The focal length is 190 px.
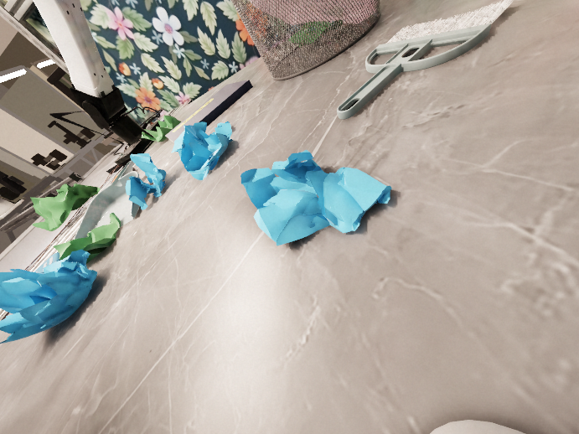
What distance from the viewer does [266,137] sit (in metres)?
0.24

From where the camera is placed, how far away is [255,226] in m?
0.15

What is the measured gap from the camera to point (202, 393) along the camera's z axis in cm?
9.4

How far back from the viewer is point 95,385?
13.0 centimetres

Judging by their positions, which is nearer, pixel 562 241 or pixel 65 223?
pixel 562 241

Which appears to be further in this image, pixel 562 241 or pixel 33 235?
pixel 33 235

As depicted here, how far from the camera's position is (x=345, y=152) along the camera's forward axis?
0.15 m

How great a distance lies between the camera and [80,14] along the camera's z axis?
382 millimetres

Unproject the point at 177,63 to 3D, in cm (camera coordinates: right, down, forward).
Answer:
(-40.8, -56.4, 71.5)

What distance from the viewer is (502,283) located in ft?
0.22

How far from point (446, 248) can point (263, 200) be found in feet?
0.39

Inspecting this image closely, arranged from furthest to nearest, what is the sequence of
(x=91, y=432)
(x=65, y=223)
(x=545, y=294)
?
1. (x=65, y=223)
2. (x=91, y=432)
3. (x=545, y=294)

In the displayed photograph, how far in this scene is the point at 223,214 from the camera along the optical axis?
18.1 centimetres

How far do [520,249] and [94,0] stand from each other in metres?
1.09

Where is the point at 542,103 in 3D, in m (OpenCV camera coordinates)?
(0.140, -0.063, 0.098)

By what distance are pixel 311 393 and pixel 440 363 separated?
5.0cm

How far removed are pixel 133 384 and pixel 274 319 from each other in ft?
0.33
